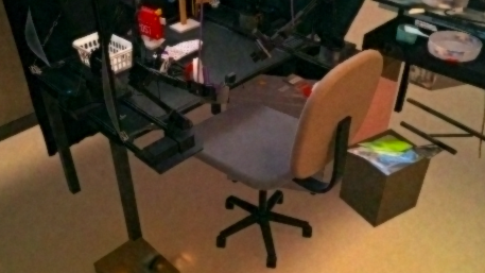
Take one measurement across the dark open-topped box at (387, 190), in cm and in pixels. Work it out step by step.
Real size ≈ 39.7 cm
Edge pixels: (340, 187), (418, 193)
Size in pixels = √((418 - 340)² + (193 - 187)²) = 78 px
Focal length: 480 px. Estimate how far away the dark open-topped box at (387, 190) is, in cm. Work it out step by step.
Distance = focal length × real size / size in pixels = 480 × 39.7 / 78 = 244.3 cm
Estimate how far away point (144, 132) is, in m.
1.905
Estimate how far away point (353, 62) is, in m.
1.564
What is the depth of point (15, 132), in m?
3.196
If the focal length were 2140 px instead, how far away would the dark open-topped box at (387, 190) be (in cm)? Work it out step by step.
Distance = focal length × real size / size in pixels = 2140 × 39.7 / 78 = 1089.2 cm
